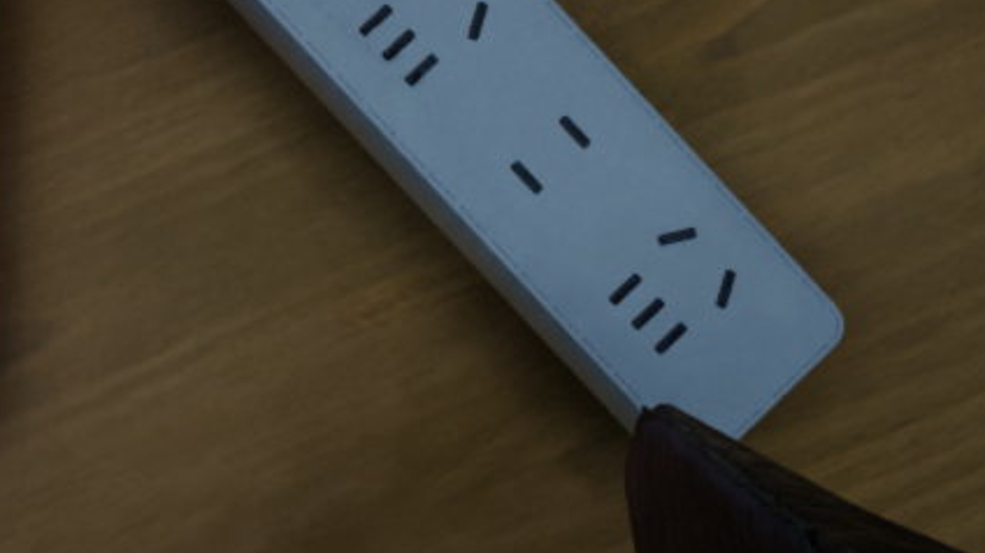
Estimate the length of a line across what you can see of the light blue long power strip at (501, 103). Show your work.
Actual span ≈ 4.6 cm
Edge pixels: (406, 192), (580, 30)
Span in the image = √((580 - 406)² + (192 - 30)²) = 238 px
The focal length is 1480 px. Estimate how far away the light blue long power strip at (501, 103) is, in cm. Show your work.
Distance from the camera = focal length · actual span / span in the image = 1480 · 4.6 / 238 = 28.6 cm
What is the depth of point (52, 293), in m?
0.303
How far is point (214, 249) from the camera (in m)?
0.305
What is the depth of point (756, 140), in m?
0.312
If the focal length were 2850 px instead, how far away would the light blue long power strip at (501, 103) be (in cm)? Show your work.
Distance from the camera = focal length · actual span / span in the image = 2850 · 4.6 / 238 = 55.1 cm
